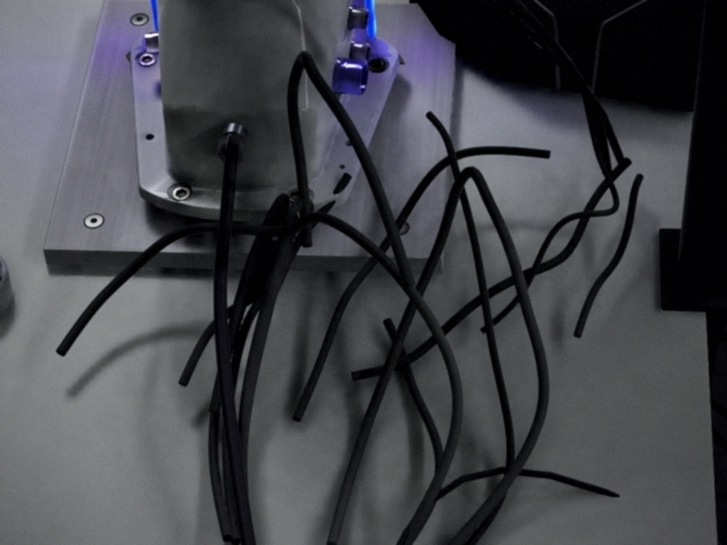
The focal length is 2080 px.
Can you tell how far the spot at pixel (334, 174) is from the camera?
I'd estimate 1.36 metres.
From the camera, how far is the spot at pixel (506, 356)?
Roughly 1.30 metres.
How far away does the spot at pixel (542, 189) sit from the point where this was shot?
The camera is 1.40 metres from the spot at pixel (542, 189).
